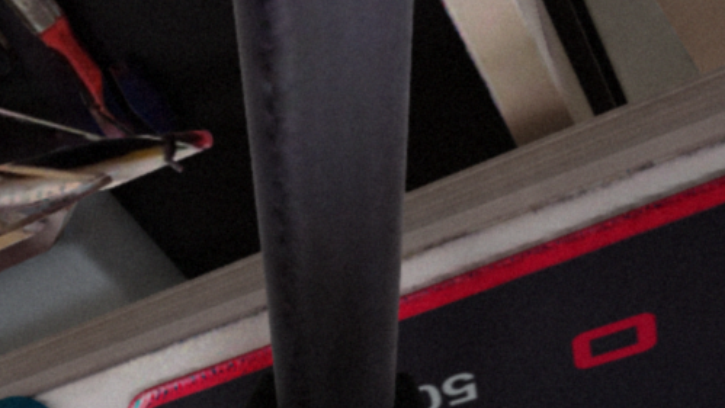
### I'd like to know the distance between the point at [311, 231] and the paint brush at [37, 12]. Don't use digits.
Twenty-six centimetres.

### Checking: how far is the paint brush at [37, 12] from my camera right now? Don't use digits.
Twenty-nine centimetres.

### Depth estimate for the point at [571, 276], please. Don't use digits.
Sixteen centimetres.

